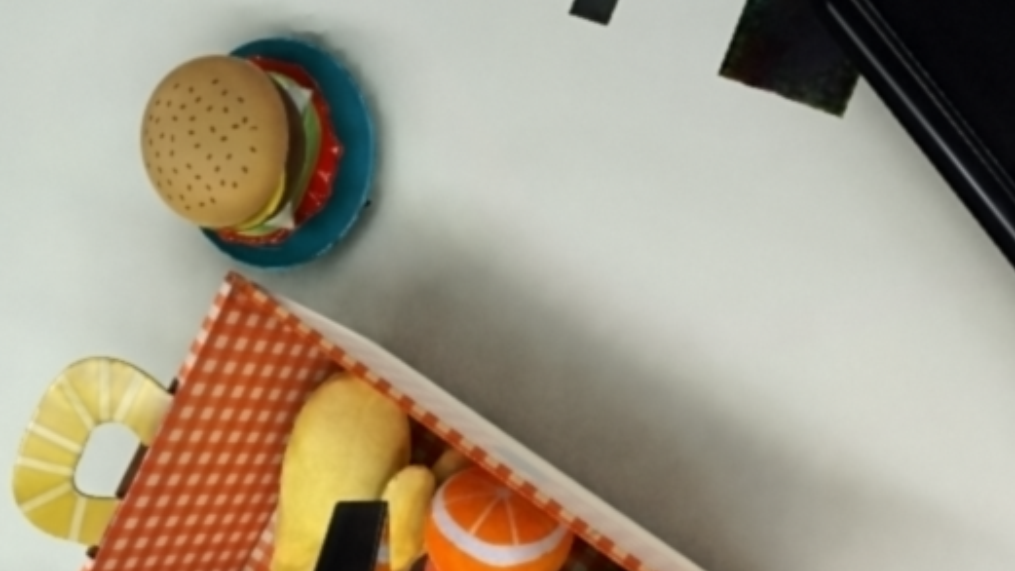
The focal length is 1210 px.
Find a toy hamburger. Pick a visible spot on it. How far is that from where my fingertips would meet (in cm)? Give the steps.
Where the fingertips would meet: at (691, 527), depth: about 17.5 cm
Toy hamburger: at (199, 174), depth: about 47.4 cm
Forward = object depth - fingertip depth = 47.4 - 17.5 = 29.9 cm
Right of the fingertips: about -14.3 cm
Down from the fingertips: about -11.4 cm
Straight-line distance = sqrt(forward^2 + right^2 + down^2) = sqrt(29.9^2 + (-14.3)^2 + (-11.4)^2) = 35.0 cm
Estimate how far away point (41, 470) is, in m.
0.460
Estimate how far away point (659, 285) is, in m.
0.481
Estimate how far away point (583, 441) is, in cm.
49.9
